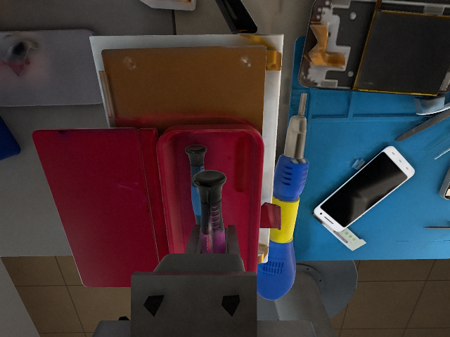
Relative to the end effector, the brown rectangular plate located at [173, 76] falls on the left.
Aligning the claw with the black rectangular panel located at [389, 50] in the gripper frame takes 16.0 centimetres to the right and 11.7 centimetres up.
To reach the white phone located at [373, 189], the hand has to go right.
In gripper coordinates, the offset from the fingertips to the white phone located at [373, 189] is 19.8 centimetres to the right, 3.9 centimetres down and 13.7 centimetres forward.
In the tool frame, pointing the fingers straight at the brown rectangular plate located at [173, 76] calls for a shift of 3.1 centimetres to the left and 9.4 centimetres up.
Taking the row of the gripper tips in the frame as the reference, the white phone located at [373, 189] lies above it.
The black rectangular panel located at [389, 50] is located 23.1 centimetres from the end effector's fingertips.
